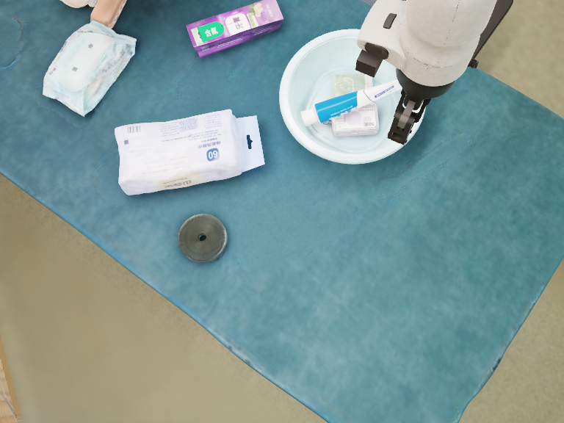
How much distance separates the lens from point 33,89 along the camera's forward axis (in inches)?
49.88

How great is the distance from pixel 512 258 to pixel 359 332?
0.30 metres

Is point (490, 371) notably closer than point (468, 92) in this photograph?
Yes

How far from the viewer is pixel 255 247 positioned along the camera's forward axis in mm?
1156

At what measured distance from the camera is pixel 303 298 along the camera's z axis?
112.7 centimetres

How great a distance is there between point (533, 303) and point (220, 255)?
1.825 ft

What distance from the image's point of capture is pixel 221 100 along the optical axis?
1240 mm

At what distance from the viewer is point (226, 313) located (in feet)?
3.70

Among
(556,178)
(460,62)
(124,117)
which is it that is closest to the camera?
(460,62)

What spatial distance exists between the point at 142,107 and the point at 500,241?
0.72 meters

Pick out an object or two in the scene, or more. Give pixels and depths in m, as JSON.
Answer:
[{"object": "black round disc", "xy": [214, 225], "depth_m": 1.153}, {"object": "purple toothpaste box", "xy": [203, 31], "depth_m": 1.233}]

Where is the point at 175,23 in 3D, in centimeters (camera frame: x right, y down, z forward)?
(-21.5, -38.1, 129.1)

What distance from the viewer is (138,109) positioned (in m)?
1.24

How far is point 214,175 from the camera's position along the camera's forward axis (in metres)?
1.15

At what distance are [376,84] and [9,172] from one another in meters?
0.73

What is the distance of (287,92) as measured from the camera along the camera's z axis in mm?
1144

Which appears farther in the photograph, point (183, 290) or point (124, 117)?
point (124, 117)

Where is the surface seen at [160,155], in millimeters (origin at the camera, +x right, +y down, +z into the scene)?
(-216, -100, 1131)
